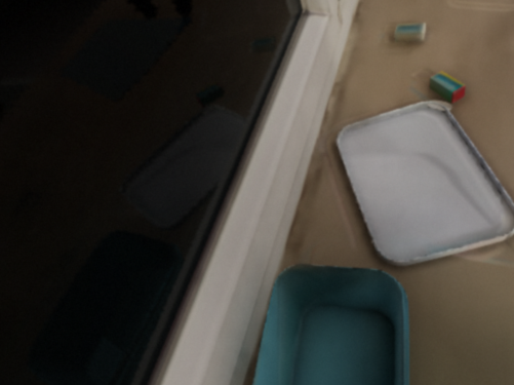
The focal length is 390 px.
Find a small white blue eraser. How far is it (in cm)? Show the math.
Position in the image: (399, 35)
Edge pixels: (395, 32), (424, 32)
Size in pixels = 424 - 395 = 29 px
Real size: about 3.5 cm
Depth = focal length * real size / size in pixels = 390 * 3.5 / 29 = 47.1 cm
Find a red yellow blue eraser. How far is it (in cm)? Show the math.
Position in the image: (448, 89)
Edge pixels: (431, 76), (463, 97)
Size in pixels = sqrt((463 - 431)^2 + (97 - 76)^2) = 38 px
Real size: about 4.1 cm
Depth = focal length * real size / size in pixels = 390 * 4.1 / 38 = 42.1 cm
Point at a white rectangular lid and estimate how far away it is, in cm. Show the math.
Position in the image: (419, 169)
Edge pixels: (358, 206), (485, 161)
Size in pixels = sqrt((485 - 358)^2 + (206 - 161)^2) = 135 px
Real size: about 12.4 cm
Depth = focal length * real size / size in pixels = 390 * 12.4 / 135 = 35.8 cm
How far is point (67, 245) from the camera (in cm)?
17.8
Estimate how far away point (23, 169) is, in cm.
15.7
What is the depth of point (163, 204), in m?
0.239
